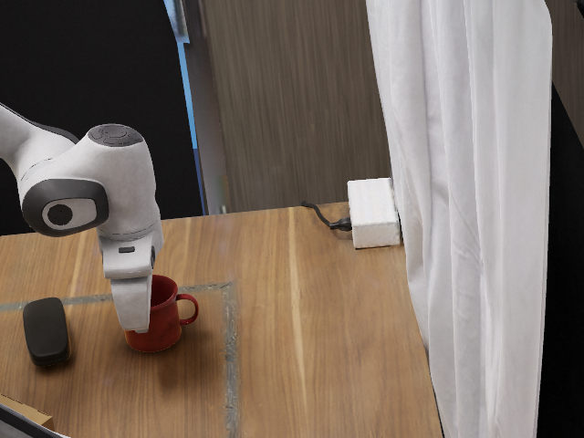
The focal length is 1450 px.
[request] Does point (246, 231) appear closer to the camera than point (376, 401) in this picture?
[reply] No.
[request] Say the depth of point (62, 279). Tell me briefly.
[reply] 2.27 m.
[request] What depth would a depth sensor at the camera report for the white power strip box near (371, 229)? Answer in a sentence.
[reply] I'd say 2.24 m.
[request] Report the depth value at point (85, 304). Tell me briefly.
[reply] Around 2.21 m.
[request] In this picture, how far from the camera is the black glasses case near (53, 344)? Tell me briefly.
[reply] 2.07 m or so.
